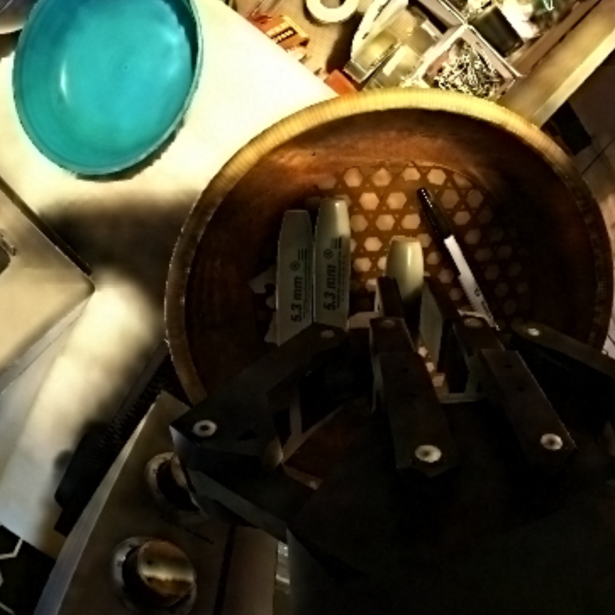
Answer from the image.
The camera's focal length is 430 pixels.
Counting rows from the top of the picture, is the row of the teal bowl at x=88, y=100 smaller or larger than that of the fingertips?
Smaller
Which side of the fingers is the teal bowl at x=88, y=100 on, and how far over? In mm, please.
Left 172 mm
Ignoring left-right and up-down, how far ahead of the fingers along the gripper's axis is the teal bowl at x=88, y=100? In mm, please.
83 mm
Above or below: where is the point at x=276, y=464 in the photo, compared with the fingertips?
Below
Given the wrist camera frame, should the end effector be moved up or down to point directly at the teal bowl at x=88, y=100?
Up
